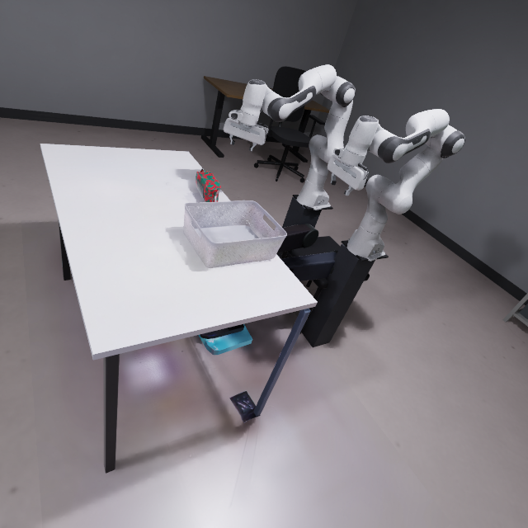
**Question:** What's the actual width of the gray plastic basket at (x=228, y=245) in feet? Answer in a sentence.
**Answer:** The real-world width of the gray plastic basket at (x=228, y=245) is close to 1.3 ft.

